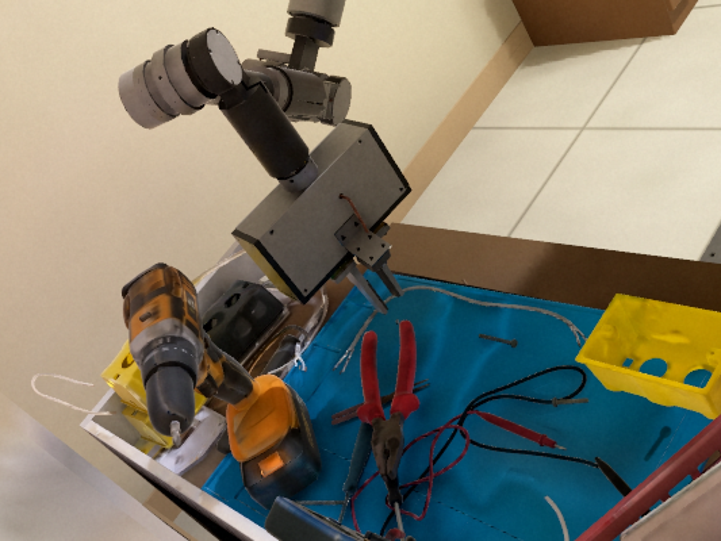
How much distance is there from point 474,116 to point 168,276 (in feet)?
6.959

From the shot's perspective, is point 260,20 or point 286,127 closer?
point 286,127

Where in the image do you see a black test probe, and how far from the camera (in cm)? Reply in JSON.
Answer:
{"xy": [618, 484], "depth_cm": 61.5}

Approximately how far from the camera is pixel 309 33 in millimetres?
997

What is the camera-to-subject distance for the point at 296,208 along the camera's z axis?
2.398ft

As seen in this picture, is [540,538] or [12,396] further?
[12,396]

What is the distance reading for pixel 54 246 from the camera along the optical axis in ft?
6.186

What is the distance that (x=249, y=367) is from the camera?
3.055 ft

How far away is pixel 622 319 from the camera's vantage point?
0.693m

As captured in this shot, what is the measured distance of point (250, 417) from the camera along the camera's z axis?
79.3cm

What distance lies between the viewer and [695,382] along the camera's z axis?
2.139ft

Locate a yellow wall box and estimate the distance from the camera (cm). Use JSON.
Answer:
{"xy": [693, 349], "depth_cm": 67.0}

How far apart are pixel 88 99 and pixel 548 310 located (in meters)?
1.424

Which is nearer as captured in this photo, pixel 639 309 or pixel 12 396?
pixel 639 309

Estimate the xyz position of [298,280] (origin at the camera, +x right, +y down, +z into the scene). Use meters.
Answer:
(-0.055, 0.009, 0.752)

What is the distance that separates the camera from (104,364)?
2.003m

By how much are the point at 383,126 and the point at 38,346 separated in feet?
3.805

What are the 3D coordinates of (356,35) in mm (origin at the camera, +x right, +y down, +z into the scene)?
(-12, -660, 2380)

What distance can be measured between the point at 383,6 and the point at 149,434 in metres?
1.787
